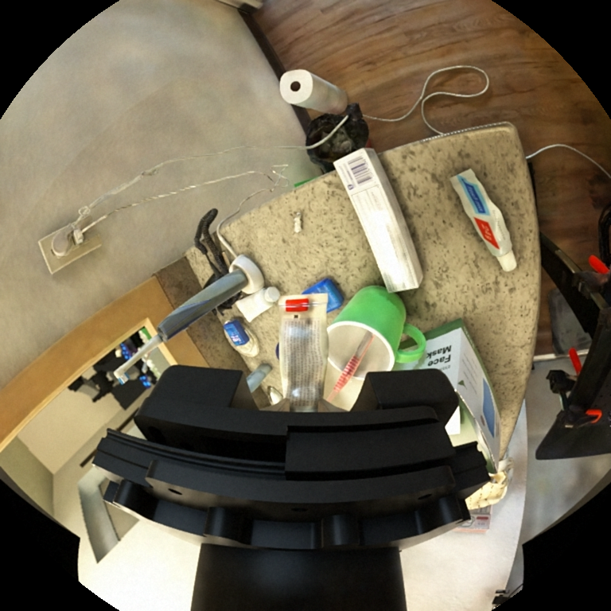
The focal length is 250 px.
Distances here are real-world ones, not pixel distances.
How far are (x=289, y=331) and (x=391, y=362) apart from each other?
0.12 meters

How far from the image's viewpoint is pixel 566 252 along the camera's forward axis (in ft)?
2.01

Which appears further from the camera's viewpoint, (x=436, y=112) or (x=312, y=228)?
(x=436, y=112)

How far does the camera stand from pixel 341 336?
0.929 feet

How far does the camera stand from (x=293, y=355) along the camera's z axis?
0.15 metres

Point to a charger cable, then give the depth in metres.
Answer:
(79, 235), 0.271 metres

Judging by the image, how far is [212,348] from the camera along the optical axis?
488mm

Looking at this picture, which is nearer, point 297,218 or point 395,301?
point 395,301

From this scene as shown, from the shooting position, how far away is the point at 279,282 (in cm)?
36.2

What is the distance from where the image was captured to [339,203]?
253 mm

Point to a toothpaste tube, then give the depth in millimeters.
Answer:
(473, 200), 165 millimeters

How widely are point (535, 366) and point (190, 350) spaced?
1.51 meters

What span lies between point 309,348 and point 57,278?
43.9 cm

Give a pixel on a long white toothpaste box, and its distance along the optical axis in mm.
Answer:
(363, 179), 199 mm

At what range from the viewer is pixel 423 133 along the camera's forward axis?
0.74 m

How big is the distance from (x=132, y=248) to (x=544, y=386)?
1.60m

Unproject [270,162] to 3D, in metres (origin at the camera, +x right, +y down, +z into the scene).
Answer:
(-0.114, -0.469, 0.711)

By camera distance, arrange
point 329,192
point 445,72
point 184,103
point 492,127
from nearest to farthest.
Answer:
point 492,127, point 329,192, point 184,103, point 445,72

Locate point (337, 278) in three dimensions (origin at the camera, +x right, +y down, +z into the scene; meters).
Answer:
(0.041, -0.035, 0.307)

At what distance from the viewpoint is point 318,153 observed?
0.83 metres

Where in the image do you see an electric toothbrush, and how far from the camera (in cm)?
[201,308], 29.4 cm
